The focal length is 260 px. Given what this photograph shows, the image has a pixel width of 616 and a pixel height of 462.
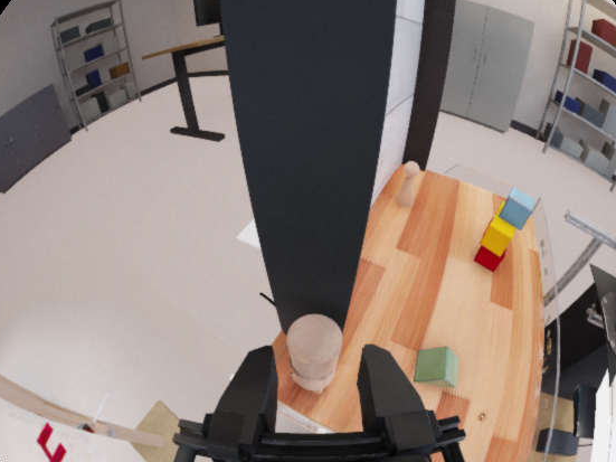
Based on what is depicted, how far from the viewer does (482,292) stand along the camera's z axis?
0.232 metres

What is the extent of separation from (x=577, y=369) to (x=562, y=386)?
0.099 meters

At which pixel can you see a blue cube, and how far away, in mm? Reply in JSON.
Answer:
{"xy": [518, 199], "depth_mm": 206}

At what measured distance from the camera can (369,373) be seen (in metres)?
0.087

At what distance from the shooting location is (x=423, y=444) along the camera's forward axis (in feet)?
0.177

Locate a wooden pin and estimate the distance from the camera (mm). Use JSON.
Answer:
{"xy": [406, 189], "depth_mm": 317}

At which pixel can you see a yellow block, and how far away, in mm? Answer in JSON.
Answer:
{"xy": [500, 237], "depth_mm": 218}

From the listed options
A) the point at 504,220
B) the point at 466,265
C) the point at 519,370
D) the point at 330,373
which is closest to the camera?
the point at 330,373

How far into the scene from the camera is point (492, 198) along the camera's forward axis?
0.348 metres

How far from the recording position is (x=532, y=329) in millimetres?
192

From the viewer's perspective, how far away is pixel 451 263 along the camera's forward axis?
0.263m

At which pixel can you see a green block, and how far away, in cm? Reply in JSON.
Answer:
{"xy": [436, 365], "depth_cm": 17.2}

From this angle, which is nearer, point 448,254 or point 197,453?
point 197,453

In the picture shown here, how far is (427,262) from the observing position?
0.265 m

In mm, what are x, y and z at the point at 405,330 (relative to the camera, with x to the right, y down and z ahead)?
(86, 88, 212)

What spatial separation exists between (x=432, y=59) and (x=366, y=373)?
1.228ft

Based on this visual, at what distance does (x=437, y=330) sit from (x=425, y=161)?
0.278 meters

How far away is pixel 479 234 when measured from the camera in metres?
0.293

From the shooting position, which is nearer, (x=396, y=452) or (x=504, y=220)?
(x=396, y=452)

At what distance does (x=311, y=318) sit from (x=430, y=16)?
378 millimetres

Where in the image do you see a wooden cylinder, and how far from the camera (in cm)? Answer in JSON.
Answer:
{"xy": [319, 343], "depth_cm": 12.4}

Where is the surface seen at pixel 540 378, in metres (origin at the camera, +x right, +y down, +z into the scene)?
(0.223, 0.140, 0.154)
